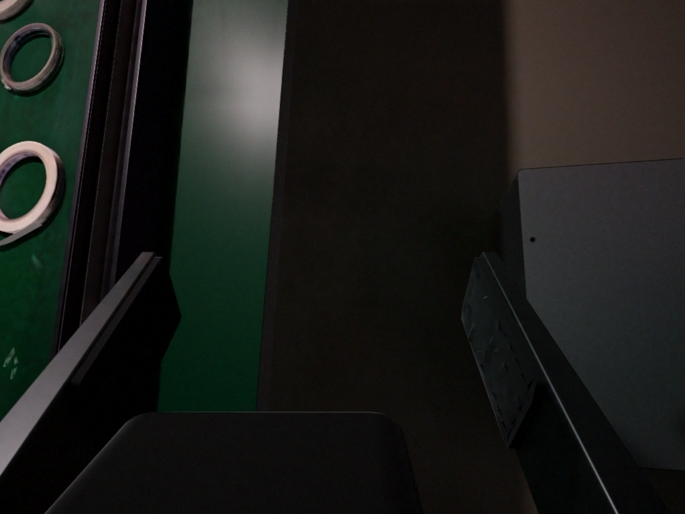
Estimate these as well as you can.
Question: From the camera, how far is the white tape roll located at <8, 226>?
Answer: 42.5 centimetres

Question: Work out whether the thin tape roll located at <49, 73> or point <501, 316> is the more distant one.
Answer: the thin tape roll located at <49, 73>

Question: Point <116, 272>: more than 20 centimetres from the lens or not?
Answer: yes

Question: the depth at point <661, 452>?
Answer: 66.2 centimetres

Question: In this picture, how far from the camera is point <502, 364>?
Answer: 9.2 centimetres

